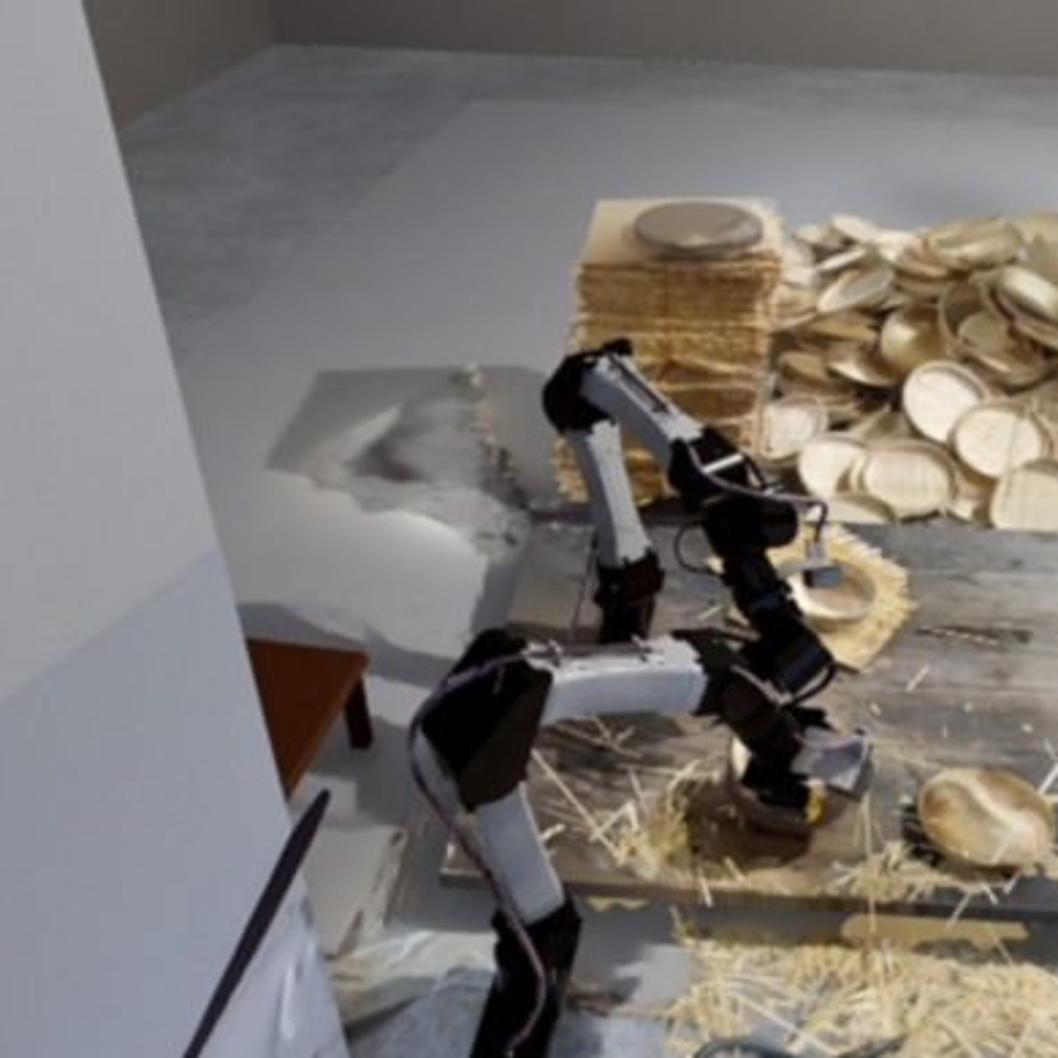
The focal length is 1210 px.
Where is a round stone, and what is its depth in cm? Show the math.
Pixel: (709, 218)
Edge pixels: (635, 229), (761, 229)
Size in pixels = 761 - 635 = 126 px
Physical size ≈ 20.1 cm
Depth = focal length · physical size / size in pixels = 1210 · 20.1 / 126 = 193.0 cm
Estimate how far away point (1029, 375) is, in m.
2.178
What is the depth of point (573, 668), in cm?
104.3
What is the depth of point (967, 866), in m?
1.425
